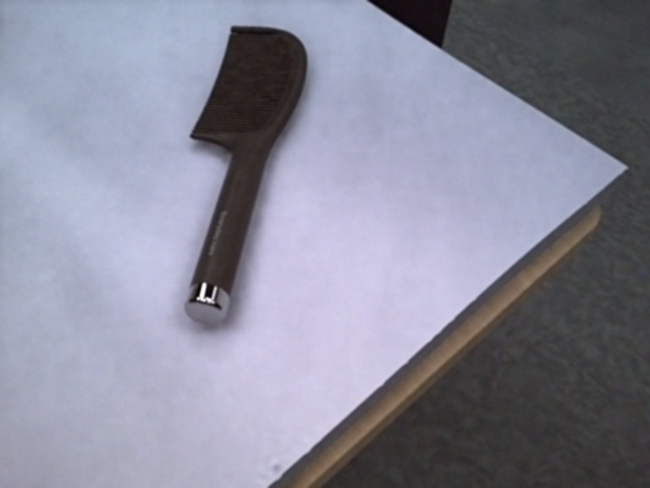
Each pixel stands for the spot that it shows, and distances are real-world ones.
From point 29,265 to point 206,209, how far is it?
8.7 cm

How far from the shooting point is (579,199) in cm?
38.0

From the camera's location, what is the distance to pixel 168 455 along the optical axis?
11.32 inches

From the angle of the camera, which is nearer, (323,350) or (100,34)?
(323,350)

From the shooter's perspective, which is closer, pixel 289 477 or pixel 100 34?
pixel 289 477

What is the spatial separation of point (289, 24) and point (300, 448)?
277 millimetres

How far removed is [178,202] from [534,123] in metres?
0.205

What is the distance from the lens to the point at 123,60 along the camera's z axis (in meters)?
0.433

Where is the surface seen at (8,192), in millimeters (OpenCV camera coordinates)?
(-159, -26, 366)

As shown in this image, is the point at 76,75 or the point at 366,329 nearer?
the point at 366,329

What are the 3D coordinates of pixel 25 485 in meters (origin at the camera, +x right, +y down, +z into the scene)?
(-0.114, 0.092, 0.278)

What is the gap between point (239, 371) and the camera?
1.021 feet

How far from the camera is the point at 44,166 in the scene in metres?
0.378

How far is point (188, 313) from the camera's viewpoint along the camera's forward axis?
313 mm

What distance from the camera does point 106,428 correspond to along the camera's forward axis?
293 millimetres

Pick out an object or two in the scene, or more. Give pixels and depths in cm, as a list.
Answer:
- dark brown comb (243, 88): 41.3 cm

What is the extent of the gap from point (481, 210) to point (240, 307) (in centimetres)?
13.4

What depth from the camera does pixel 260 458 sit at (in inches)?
11.35
